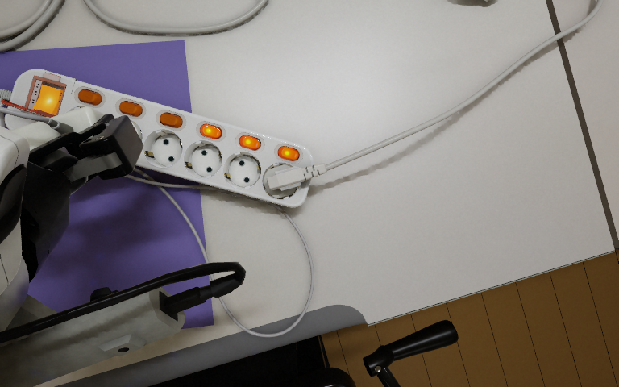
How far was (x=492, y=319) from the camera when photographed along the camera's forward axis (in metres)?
1.142

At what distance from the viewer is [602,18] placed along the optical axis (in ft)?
1.407

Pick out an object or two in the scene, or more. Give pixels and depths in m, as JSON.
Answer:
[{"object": "white cord", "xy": [407, 134], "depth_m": 0.337}, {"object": "white charger cable", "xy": [305, 308], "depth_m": 0.396}, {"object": "tangled white cables", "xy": [116, 24], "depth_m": 0.381}, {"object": "white plug", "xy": [274, 177], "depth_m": 0.338}]

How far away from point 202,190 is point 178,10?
20.9 centimetres

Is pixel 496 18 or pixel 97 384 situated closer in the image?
pixel 97 384

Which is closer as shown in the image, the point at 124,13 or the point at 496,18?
the point at 124,13

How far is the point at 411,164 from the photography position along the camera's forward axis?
410mm

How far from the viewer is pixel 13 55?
1.241 feet

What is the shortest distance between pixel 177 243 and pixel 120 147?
19.0cm

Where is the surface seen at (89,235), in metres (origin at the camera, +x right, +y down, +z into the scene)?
(-0.247, 0.047, 0.382)

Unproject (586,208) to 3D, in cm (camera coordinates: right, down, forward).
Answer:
(34.6, 1.9, 42.5)

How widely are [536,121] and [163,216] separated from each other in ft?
1.520

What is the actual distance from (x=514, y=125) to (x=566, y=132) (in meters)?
0.068

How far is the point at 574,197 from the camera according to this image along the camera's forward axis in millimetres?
424

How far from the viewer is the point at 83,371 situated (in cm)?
38.2

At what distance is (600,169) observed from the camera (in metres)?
0.427

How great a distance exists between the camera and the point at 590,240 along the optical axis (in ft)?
1.395
